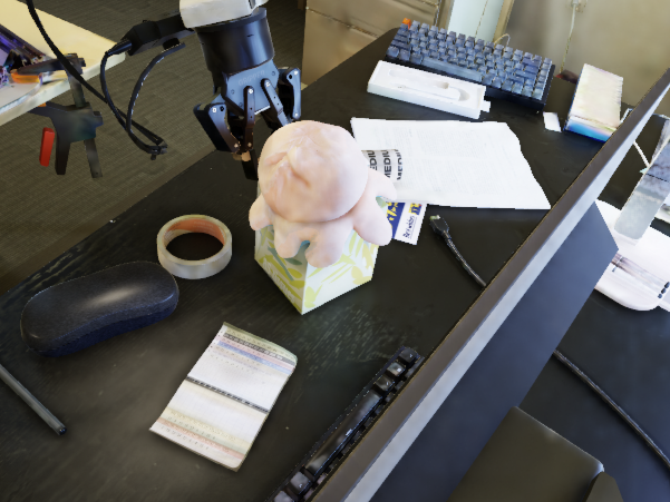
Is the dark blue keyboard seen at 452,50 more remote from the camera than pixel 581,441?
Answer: Yes.
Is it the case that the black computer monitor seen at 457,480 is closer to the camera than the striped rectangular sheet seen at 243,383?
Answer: Yes.
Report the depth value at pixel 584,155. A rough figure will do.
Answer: 108 cm.
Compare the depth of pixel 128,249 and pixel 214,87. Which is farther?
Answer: Pixel 128,249.
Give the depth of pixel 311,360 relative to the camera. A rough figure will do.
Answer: 71 cm.
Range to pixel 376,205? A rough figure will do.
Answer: 67 cm.
